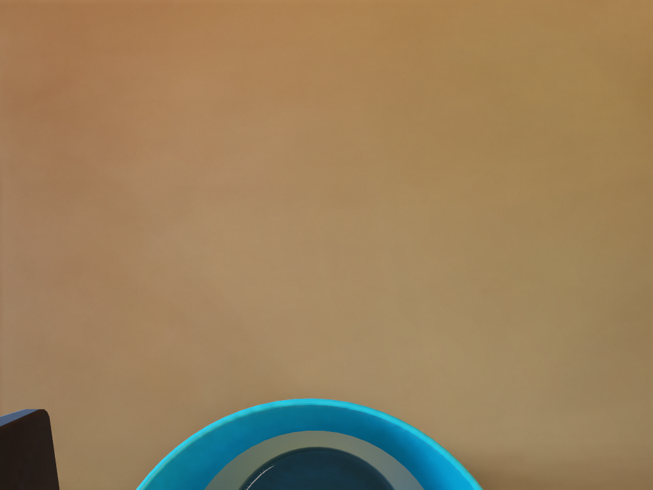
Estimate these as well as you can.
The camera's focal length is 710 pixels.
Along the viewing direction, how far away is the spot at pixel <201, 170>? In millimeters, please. 235 millimetres.
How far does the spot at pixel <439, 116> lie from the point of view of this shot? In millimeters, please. 240 millimetres.
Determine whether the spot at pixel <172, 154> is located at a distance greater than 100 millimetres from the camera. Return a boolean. True
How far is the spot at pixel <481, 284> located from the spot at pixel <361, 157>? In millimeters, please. 57 millimetres.
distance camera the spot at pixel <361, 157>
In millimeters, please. 236 millimetres.
